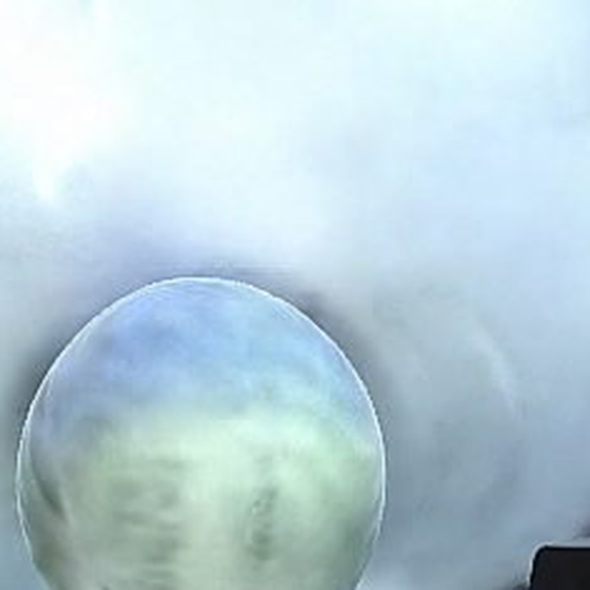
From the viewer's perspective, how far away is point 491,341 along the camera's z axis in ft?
0.406

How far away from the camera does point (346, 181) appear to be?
0.351 feet

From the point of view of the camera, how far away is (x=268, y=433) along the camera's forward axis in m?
0.070

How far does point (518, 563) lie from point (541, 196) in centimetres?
10.7

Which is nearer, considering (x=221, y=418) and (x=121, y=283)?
(x=221, y=418)

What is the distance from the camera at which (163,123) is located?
97mm

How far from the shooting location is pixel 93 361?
7.4 centimetres

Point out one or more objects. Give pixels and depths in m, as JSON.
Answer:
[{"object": "white ovoid", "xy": [161, 421], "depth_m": 0.068}]

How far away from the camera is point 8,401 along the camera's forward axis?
10.7cm

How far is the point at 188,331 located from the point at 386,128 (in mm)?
57

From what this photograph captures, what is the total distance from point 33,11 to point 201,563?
96 mm

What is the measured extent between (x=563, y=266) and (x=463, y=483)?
0.058 metres

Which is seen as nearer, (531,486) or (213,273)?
(213,273)

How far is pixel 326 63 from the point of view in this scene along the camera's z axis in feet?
0.328

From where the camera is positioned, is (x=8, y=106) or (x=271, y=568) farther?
(x=8, y=106)

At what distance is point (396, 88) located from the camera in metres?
0.104

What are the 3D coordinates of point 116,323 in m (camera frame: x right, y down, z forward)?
(-0.026, 0.004, 0.079)

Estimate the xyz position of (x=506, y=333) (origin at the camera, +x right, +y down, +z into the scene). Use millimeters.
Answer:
(49, 10, 124)
